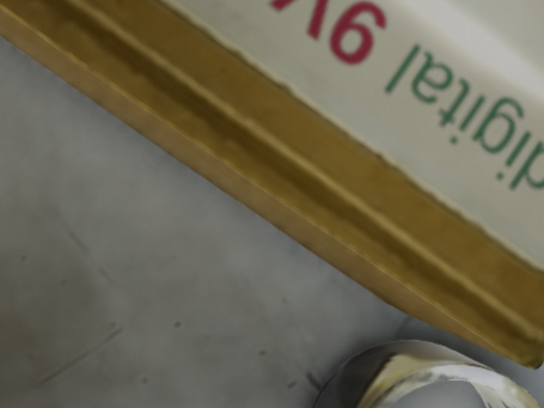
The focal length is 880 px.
Question: From where this photo was taken, how far away is pixel column 124, row 157, in millimeters?
Answer: 170mm

Question: Say the depth of pixel column 80, row 316. [millimeters]
Answer: 170mm

Question: Need to know if pixel column 105, row 329 is further from the camera than pixel column 413, row 135. Answer yes or no.
Answer: Yes

Question: What's the camera depth reading for pixel column 72, row 190, in millimeters?
Answer: 168mm

Question: Please tell me whether pixel column 336, row 381 or pixel column 472, row 81 is farther from the camera.
Answer: Pixel column 336, row 381

Question: Roughly how far is pixel column 336, row 381 from pixel column 124, row 157 in the actual scene, in millimeters?
Answer: 61mm

